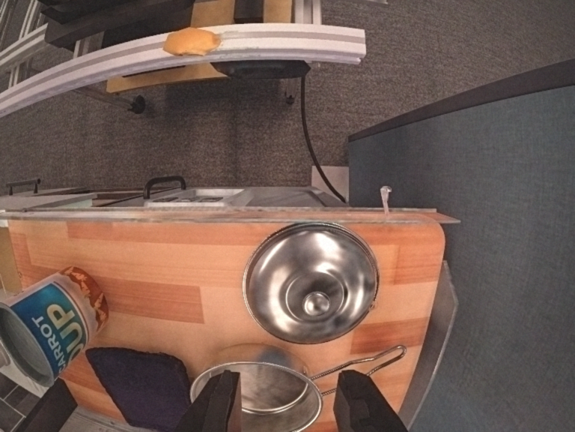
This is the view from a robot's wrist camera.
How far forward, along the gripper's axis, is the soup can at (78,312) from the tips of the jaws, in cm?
Looks like 4.4 centimetres.

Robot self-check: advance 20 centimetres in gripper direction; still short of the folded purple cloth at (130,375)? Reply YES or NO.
NO.

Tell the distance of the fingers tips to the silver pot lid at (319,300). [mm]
Close to 62 millimetres.

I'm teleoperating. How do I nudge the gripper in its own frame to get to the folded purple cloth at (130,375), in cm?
Go 13.6 centimetres to the left, 8.1 centimetres down and 6.7 centimetres forward.

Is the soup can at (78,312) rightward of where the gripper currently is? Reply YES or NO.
NO.

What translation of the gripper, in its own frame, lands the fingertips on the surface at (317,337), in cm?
The TCP reaches the surface at (317,337) after a tool-frame translation of 2.0 centimetres to the right, 2.6 centimetres down and 7.1 centimetres forward.

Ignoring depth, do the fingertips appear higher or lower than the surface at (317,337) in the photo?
In the photo, the fingertips appear lower than the surface at (317,337).

